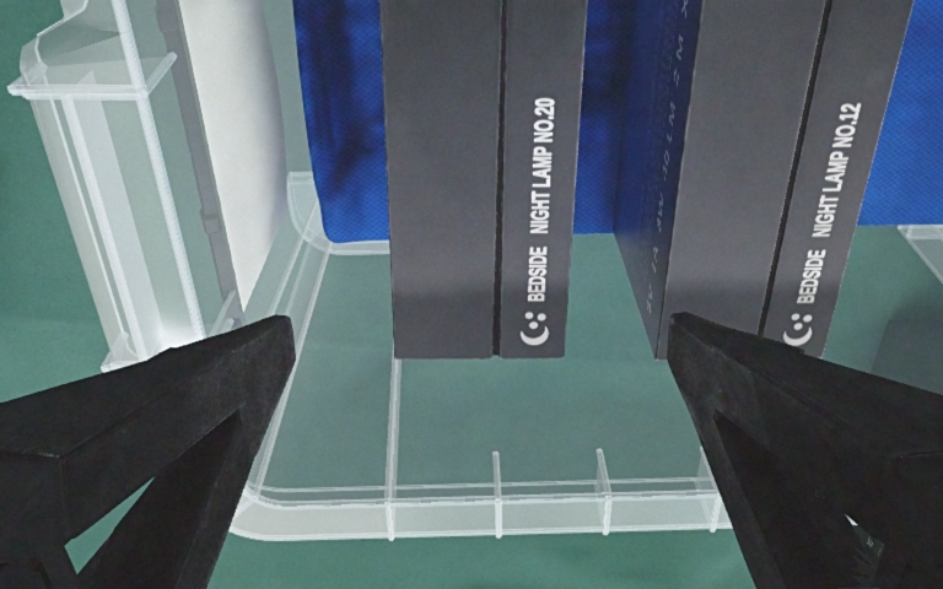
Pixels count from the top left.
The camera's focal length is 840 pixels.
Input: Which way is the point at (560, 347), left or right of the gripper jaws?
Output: Right!
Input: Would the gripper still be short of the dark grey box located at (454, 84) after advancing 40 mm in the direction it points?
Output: Yes
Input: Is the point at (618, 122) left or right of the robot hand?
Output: Right for the point at (618, 122).
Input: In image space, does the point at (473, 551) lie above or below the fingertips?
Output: The point at (473, 551) appears below the fingertips in the 2D image.
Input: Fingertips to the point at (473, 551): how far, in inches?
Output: I estimate 13.8 in.
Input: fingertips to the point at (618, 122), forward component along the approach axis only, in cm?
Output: 16.3 cm along the approach axis.
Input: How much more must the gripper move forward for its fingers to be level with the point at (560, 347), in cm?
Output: Approximately 7.5 cm.
